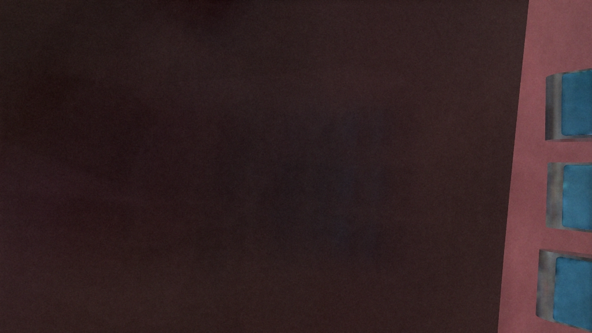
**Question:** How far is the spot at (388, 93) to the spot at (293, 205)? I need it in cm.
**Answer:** 6.3

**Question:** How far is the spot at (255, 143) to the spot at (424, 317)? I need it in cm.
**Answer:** 11.1

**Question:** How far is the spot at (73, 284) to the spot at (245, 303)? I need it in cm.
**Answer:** 5.2

